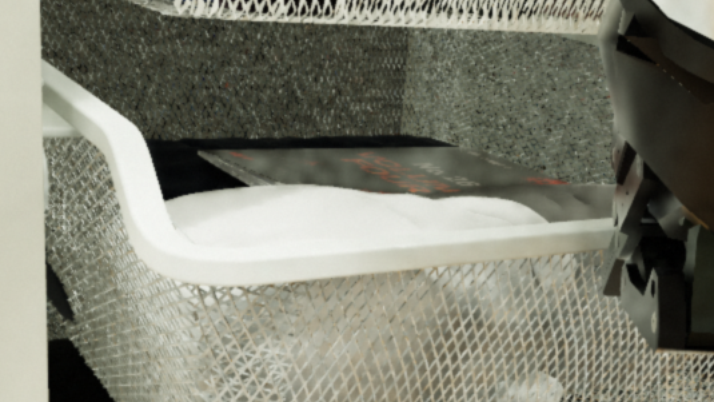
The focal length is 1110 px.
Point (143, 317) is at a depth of 17 inches.
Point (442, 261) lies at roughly 15 inches from the camera.
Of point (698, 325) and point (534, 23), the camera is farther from point (534, 23).
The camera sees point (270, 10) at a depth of 17 inches.
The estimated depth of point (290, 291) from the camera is 14 inches.
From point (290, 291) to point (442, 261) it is 2 inches.
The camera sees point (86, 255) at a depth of 20 inches.
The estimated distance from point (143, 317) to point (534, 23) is 8 inches.
